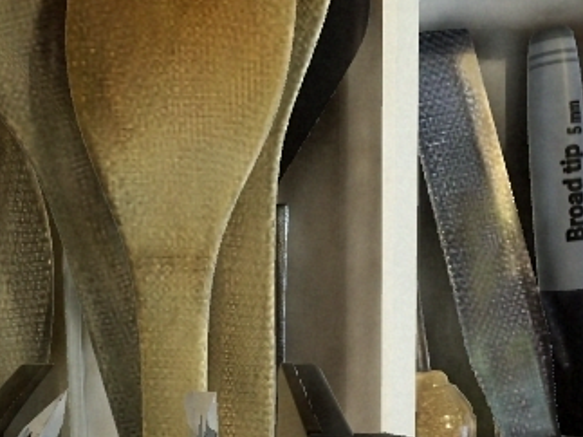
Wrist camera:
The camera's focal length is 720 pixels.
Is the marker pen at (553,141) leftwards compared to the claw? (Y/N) N.
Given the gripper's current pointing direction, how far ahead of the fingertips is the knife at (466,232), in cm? 11.8 cm.
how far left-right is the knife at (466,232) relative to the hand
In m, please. 0.095 m right.
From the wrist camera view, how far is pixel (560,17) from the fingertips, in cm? 20.5 cm.
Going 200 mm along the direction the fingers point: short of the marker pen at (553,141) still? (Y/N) N.
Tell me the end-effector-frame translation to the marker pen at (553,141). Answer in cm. 12.2 cm right, 5.0 cm up, 12.0 cm forward.
